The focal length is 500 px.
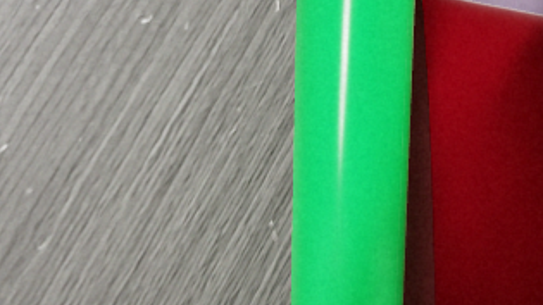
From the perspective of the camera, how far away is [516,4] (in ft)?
0.406

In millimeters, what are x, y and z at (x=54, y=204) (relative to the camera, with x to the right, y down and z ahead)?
(-77, 19, 205)

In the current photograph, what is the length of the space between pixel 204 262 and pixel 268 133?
0.060 meters

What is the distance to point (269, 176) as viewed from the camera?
22.4cm

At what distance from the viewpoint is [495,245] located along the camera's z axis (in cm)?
7.1

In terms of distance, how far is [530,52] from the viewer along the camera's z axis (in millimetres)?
82

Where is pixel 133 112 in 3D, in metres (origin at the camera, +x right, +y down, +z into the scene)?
(-0.051, -0.016, 0.211)

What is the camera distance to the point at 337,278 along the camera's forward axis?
6.5 centimetres

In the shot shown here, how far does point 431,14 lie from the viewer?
0.270 feet

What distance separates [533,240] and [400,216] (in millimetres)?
23

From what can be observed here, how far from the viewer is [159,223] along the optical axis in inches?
8.43

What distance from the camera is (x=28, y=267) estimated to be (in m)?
0.204

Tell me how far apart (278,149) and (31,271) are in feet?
0.336

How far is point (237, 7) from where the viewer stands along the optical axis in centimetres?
21.9

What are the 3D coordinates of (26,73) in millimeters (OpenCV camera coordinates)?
(-85, -29, 202)
